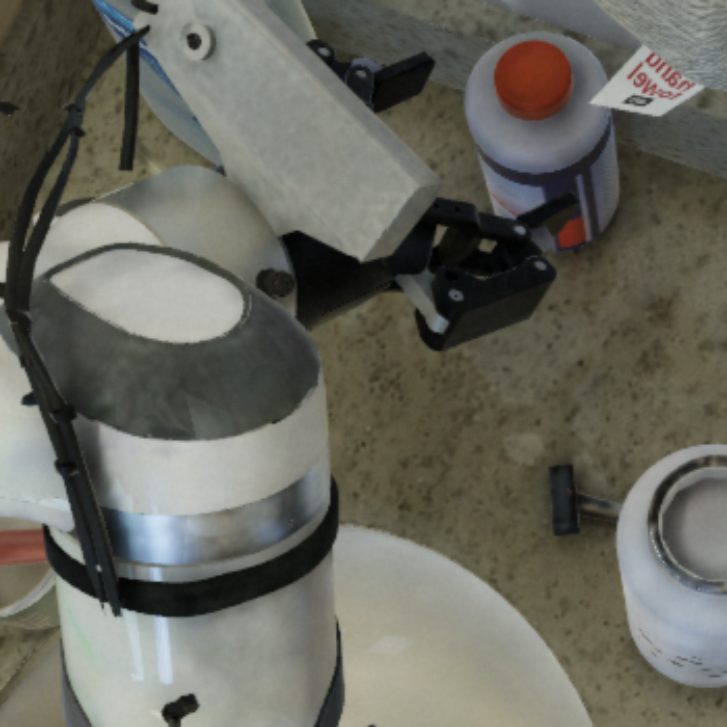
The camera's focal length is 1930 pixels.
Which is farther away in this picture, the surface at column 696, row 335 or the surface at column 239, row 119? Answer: The surface at column 696, row 335
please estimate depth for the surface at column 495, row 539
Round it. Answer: 95cm
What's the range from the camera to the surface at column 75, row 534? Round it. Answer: 61cm
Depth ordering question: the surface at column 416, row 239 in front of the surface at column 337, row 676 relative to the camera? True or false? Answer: False
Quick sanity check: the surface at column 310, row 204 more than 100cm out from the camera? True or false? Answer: False
